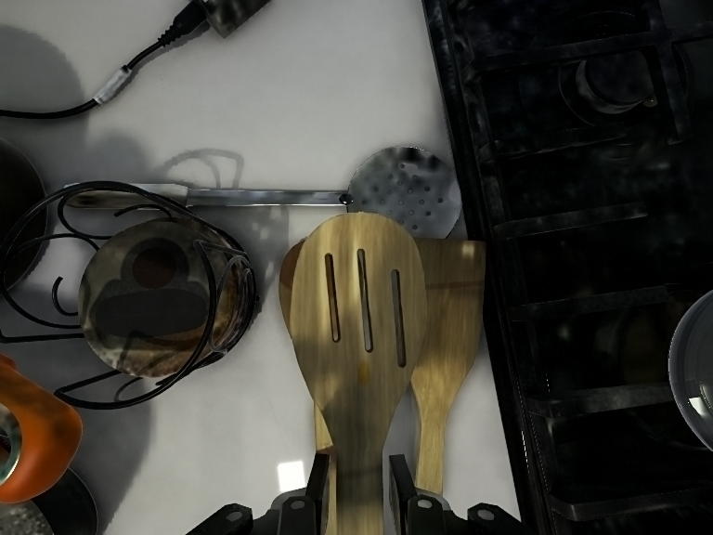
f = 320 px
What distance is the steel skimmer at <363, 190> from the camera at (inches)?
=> 10 inches from the camera.
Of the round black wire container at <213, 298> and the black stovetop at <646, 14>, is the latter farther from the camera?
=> Yes
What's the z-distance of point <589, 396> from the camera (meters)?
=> Close to 0.20 meters.
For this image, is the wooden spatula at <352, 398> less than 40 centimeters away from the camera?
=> Yes
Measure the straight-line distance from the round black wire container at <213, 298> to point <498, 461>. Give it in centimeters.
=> My estimate is 22 centimeters.
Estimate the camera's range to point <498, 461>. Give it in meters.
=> 0.23 meters.
